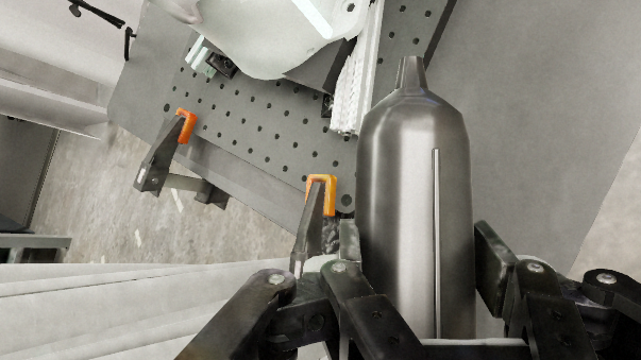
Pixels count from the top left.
Let me know the depth of pixel x=465, y=298.
A. 243mm
B. 421mm
C. 80mm
D. 140mm
=> D. 140mm
Let me know the depth of pixel x=455, y=119.
A. 973mm
B. 278mm
C. 149mm
D. 520mm
=> C. 149mm
Let me know the depth of pixel x=443, y=60.
A. 137mm
B. 348mm
C. 218mm
=> B. 348mm
